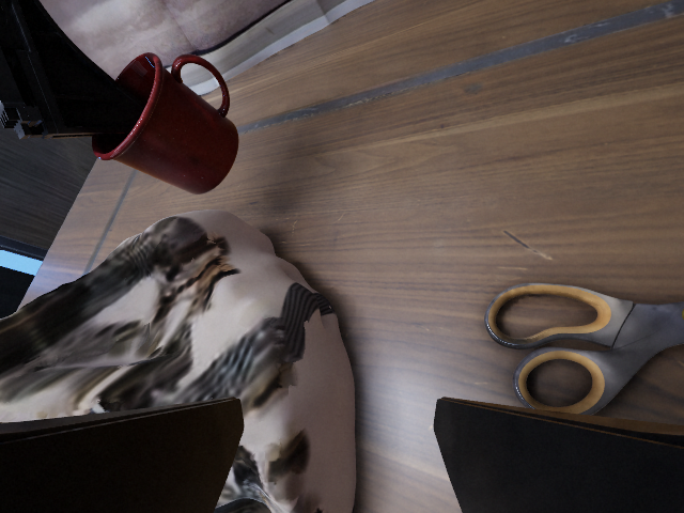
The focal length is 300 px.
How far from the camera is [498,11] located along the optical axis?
1.049 ft

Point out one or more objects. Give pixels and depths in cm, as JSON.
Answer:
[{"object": "red cup", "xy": [201, 161], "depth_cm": 25.3}]

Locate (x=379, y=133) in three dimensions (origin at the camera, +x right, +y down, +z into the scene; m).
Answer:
(0.042, -0.136, 0.334)

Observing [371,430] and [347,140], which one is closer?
[371,430]

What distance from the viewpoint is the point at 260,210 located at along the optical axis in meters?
0.379

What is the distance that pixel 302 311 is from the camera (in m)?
0.225

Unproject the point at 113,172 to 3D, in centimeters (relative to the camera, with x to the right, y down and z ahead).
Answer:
(-48.4, -17.8, 64.2)

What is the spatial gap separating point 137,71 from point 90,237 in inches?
18.48

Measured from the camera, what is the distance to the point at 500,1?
0.323m

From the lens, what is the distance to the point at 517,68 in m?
0.284

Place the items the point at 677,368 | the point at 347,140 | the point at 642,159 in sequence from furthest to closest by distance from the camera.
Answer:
the point at 347,140 > the point at 642,159 > the point at 677,368

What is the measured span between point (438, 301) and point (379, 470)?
129 mm

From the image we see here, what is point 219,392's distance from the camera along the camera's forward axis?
0.594 ft

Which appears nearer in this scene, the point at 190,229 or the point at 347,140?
the point at 190,229

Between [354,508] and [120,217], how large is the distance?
58.9 centimetres

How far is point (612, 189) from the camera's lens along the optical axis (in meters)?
0.213

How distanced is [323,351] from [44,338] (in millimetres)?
191

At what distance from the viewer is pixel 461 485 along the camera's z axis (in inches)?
2.74
